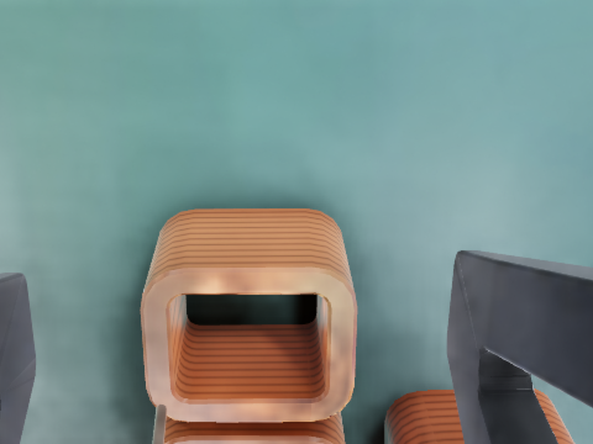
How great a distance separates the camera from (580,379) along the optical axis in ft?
0.218

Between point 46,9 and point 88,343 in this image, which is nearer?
point 46,9

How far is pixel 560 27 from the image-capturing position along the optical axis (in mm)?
124

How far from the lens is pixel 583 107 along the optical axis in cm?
12.9

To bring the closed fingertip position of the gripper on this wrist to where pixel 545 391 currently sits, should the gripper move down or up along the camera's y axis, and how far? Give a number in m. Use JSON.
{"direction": "down", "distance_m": 0.018}

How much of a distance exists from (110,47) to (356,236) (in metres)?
0.048

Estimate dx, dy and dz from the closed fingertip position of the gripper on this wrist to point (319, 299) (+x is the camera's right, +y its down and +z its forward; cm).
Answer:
(1.1, 0.1, 2.8)

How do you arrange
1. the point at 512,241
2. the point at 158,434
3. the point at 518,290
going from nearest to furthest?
the point at 518,290 < the point at 158,434 < the point at 512,241

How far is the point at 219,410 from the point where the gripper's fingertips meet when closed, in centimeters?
2.3

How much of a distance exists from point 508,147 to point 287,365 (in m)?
0.048

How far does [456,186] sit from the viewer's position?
13.3cm

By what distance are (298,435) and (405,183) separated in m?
0.042

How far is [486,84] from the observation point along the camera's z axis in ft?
0.416

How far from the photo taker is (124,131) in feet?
0.418

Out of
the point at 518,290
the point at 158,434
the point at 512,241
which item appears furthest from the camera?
the point at 512,241

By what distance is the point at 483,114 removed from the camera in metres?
0.129

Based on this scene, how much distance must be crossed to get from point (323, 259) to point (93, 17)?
0.048 m

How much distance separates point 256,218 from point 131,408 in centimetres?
4.5

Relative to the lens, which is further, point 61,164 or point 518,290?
point 61,164

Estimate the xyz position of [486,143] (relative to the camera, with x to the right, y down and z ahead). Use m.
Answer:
(0.029, -0.012, 0.130)

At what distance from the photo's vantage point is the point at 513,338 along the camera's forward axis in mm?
81

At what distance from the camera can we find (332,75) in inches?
4.94

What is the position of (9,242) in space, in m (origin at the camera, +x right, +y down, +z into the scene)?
(-0.046, 0.003, 0.134)

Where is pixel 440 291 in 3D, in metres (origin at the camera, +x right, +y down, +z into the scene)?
(0.024, 0.012, 0.140)

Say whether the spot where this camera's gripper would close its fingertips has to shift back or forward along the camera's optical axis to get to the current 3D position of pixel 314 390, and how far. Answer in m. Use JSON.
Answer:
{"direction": "forward", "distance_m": 0.018}

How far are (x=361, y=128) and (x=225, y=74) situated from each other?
0.073 feet
